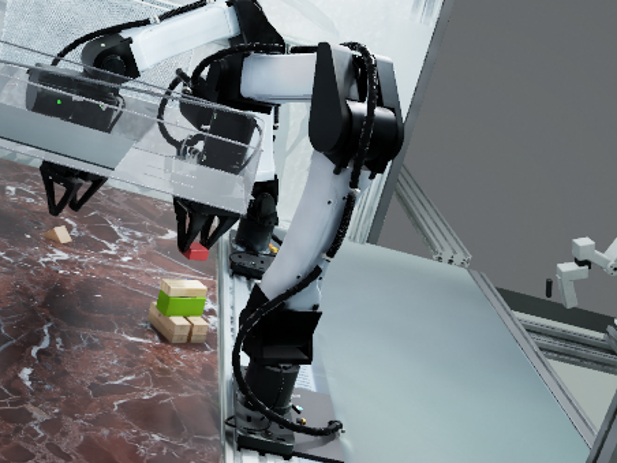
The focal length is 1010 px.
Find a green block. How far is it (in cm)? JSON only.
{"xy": [190, 310], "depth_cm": 143.8}
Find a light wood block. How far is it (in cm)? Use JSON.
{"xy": [189, 284], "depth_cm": 143.2}
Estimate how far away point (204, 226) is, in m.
1.427
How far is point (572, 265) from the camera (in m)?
1.921
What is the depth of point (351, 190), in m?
1.159
